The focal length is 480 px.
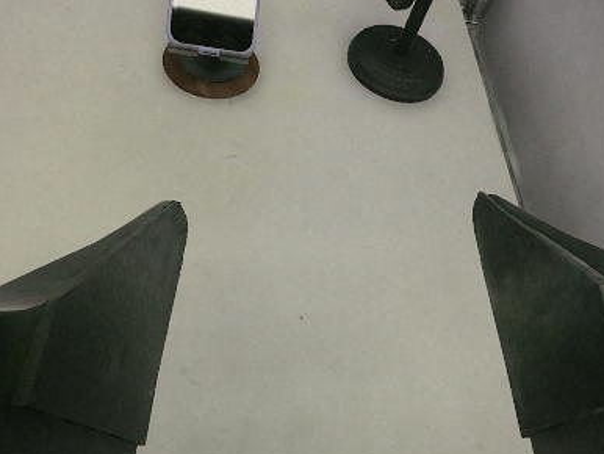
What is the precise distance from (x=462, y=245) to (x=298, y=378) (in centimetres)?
19.4

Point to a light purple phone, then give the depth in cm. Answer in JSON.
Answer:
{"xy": [212, 16], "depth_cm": 41.1}

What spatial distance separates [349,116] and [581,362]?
1.390 feet

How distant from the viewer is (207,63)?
47.2 cm

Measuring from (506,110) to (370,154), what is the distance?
247 millimetres

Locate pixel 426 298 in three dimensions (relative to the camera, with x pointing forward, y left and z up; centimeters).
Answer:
(40.0, -10.3, -5.9)

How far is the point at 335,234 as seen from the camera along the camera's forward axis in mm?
415

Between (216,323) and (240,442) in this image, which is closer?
(240,442)

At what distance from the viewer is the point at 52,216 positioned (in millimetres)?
375

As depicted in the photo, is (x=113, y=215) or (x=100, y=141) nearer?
(x=113, y=215)

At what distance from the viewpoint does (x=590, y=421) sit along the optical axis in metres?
0.093

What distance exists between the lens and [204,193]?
410 millimetres

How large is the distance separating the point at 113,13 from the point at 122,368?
48.6cm

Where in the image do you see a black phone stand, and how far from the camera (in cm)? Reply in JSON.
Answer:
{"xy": [387, 72], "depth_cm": 50.7}

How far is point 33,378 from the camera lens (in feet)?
0.263

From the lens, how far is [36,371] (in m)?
0.081

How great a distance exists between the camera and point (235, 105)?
18.37 inches

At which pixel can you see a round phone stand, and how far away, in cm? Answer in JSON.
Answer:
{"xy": [238, 77], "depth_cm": 47.3}

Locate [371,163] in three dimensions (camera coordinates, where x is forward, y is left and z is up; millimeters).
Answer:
(463, -68, 62)

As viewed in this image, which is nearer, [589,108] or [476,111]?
[589,108]
